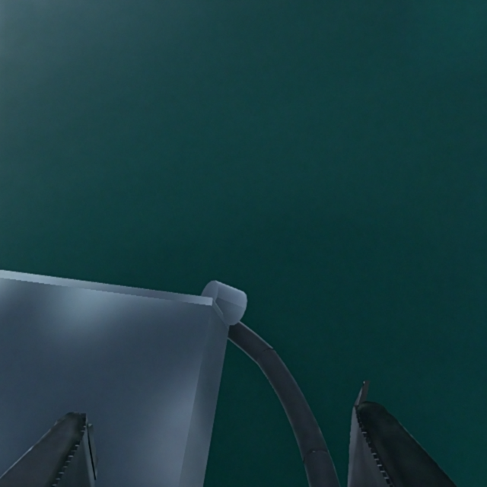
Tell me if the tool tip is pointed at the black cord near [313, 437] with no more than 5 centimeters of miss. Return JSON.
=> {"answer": true}
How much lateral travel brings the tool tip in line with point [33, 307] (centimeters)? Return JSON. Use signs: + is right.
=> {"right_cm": -4.2}
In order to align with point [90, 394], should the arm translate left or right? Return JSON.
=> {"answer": "left"}
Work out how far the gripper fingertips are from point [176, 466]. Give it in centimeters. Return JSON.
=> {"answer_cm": 2.6}
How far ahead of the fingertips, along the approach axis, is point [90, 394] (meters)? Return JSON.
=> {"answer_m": 0.023}
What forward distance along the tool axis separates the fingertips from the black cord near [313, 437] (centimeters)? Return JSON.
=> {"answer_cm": 1.7}
